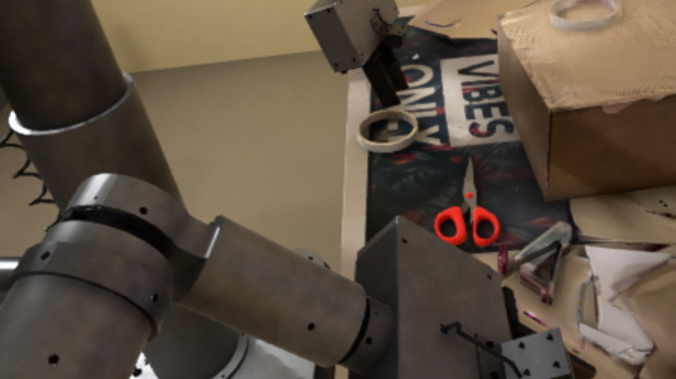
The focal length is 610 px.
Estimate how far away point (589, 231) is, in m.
0.637
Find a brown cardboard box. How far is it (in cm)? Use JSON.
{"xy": [643, 117], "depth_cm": 61.8}
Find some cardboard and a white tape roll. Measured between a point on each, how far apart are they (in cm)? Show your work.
Cardboard: pixel (649, 212), depth ≈ 64.9 cm
White tape roll: pixel (413, 133), depth ≈ 79.9 cm
Gap across the image ≈ 25.8 cm
Depth gap = 79.9 − 64.9 = 15.0 cm
Total distance = √(gap across the image² + depth gap²) = √(25.8² + 15.0²) = 29.8 cm
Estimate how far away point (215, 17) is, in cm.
259.9
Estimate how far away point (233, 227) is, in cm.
27.5
